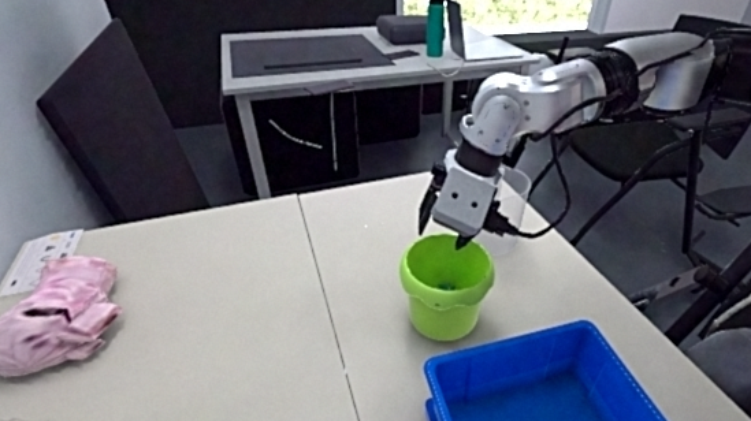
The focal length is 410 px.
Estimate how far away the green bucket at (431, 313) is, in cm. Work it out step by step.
True size ≈ 13.5 cm
Edge pixels: (447, 233), (447, 340)
Size in pixels = 340 - 233 = 107 px
Depth = focal length * true size / size in pixels = 410 * 13.5 / 107 = 51.7 cm
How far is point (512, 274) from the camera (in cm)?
63.1
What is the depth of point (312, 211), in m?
0.742
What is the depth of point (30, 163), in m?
0.726
